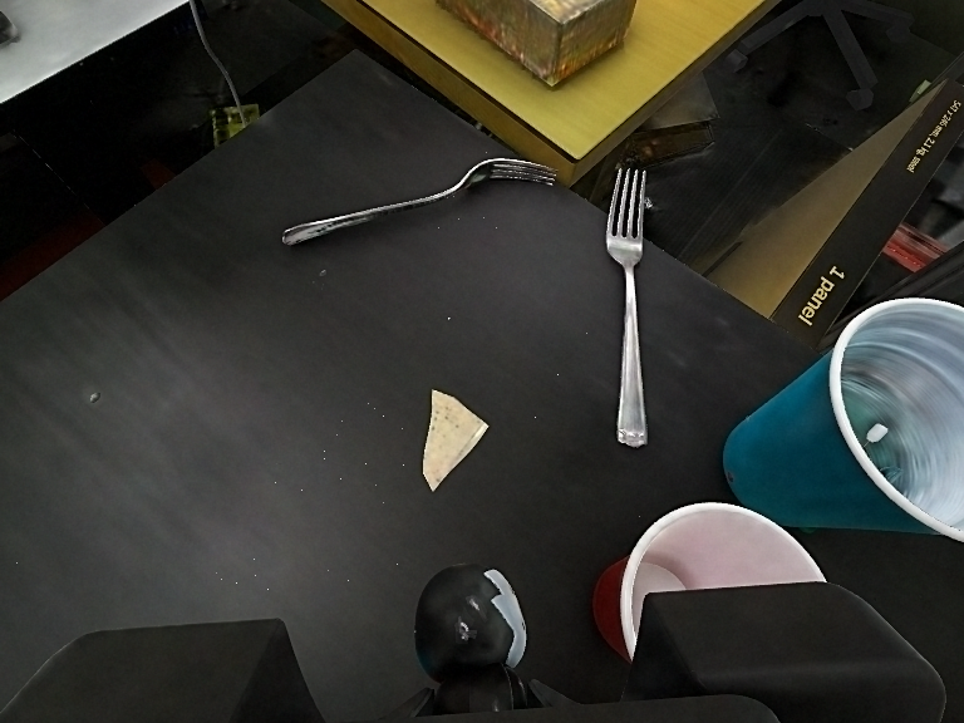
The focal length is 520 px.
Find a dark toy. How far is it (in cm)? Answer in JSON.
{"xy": [476, 645], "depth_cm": 13.0}
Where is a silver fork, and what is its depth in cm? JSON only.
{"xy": [628, 418], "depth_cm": 30.4}
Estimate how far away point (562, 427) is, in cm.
30.2
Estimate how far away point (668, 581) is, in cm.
23.8
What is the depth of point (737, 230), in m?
1.283
